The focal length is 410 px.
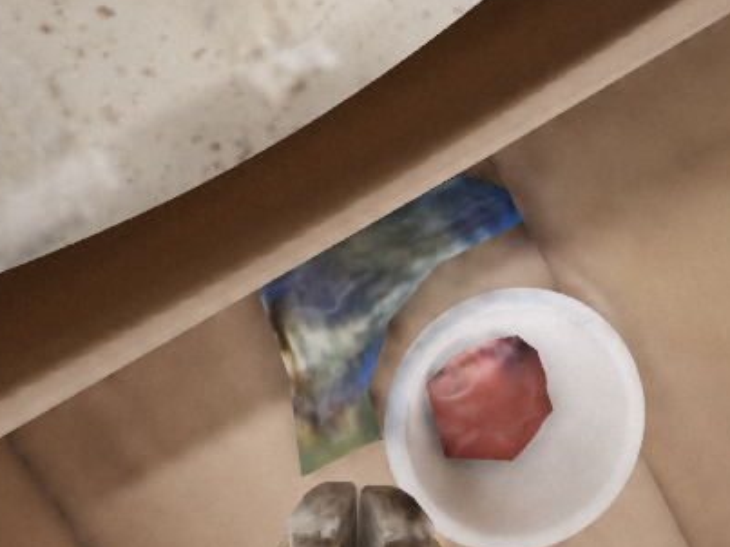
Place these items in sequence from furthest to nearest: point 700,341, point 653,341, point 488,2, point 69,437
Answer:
point 69,437
point 653,341
point 700,341
point 488,2

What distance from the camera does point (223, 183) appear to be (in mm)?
18

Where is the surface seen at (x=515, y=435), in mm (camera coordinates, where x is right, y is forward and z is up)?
(85, 242, -94)

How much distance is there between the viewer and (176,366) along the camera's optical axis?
234 millimetres

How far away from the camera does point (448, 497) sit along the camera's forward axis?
0.22 meters

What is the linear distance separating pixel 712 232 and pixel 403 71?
0.17 m

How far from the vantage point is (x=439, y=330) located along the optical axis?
204 millimetres

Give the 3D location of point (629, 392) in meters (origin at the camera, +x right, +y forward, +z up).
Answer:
(0.134, 0.219, -0.061)

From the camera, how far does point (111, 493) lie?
0.760 feet

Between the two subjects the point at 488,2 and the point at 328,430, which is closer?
the point at 488,2

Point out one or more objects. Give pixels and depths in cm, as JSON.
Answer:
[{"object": "small red bag", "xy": [502, 413], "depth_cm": 23.9}]

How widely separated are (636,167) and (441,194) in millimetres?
95

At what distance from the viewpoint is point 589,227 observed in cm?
20.3

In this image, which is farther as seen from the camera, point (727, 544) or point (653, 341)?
point (727, 544)

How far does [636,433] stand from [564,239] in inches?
4.21

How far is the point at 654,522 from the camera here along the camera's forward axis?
279 millimetres

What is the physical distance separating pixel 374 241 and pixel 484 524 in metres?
0.16

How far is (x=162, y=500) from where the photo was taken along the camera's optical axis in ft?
0.77
